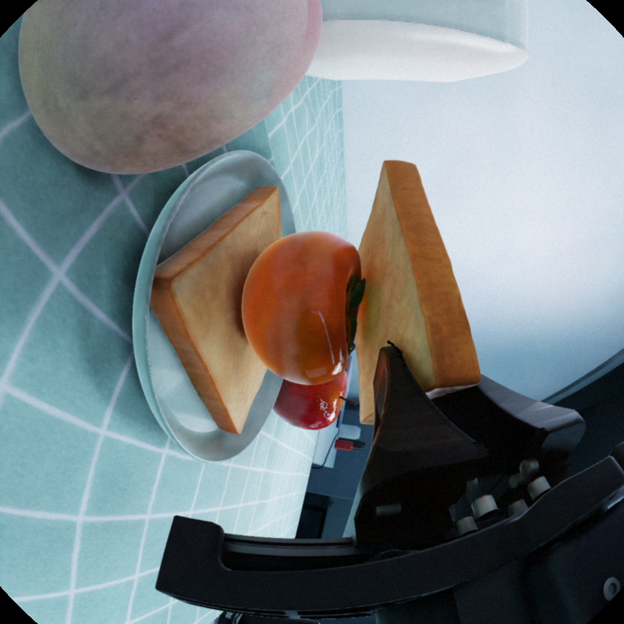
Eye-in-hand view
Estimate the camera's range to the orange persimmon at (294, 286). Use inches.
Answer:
4.7 in
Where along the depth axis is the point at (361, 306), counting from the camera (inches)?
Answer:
7.2 in
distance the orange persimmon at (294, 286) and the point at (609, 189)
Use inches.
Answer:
34.4 in
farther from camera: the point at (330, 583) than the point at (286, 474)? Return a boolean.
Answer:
false
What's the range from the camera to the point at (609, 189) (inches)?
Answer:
15.6 in
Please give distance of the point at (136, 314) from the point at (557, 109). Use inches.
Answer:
29.3 in
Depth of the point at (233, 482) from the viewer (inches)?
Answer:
8.1 in
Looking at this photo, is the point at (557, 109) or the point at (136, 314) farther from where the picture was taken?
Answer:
the point at (557, 109)
